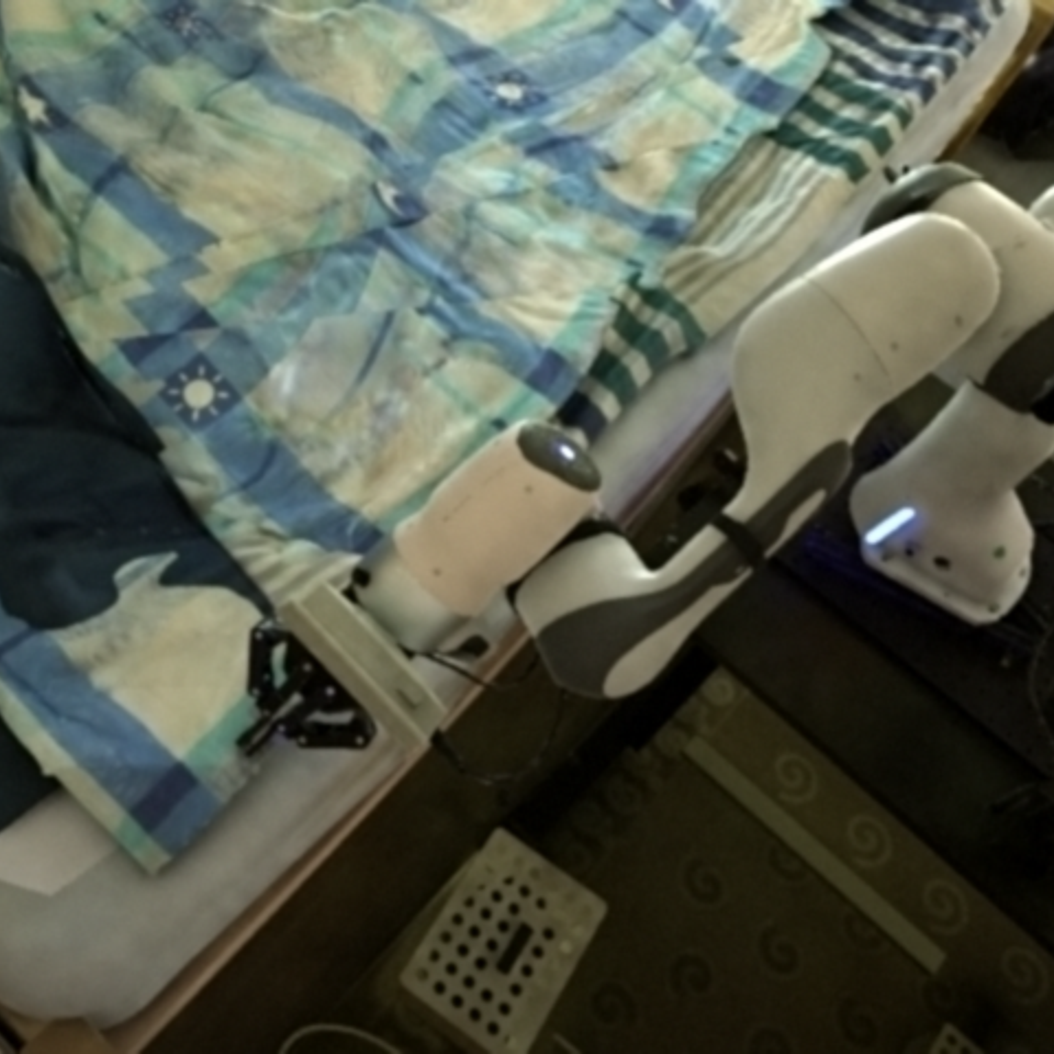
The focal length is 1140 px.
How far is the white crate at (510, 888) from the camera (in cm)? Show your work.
Real size: about 32.1 cm
Edges: (448, 1037), (557, 868)
Size in pixels = sqrt((557 - 448)^2 + (1037 - 868)^2) = 201 px
Depth = focal length * real size / size in pixels = 1140 * 32.1 / 201 = 182.1 cm
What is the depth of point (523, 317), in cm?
122.4
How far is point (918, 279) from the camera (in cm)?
77.4
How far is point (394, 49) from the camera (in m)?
1.449
